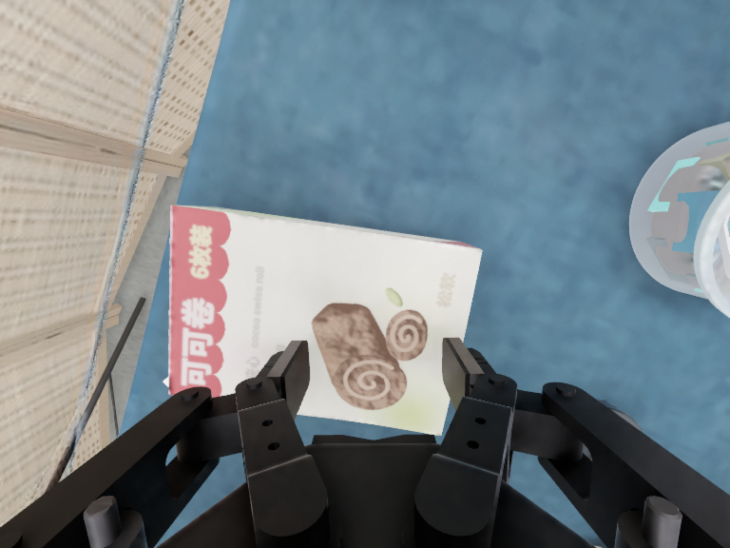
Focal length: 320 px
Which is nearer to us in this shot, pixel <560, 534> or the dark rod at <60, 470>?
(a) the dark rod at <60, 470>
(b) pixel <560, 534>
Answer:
b
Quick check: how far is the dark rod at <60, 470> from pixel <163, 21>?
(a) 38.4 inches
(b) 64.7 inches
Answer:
a
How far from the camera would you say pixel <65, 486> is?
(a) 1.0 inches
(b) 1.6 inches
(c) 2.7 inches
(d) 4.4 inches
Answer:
c
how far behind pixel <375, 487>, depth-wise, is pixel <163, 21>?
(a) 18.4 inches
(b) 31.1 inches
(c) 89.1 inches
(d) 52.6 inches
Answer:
a
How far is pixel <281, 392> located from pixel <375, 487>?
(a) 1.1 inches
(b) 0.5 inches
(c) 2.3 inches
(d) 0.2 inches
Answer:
c
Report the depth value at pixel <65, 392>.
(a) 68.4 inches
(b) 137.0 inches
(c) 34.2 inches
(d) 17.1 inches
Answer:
c
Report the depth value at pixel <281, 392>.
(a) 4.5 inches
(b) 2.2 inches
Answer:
a
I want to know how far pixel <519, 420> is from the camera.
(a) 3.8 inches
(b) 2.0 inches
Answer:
a
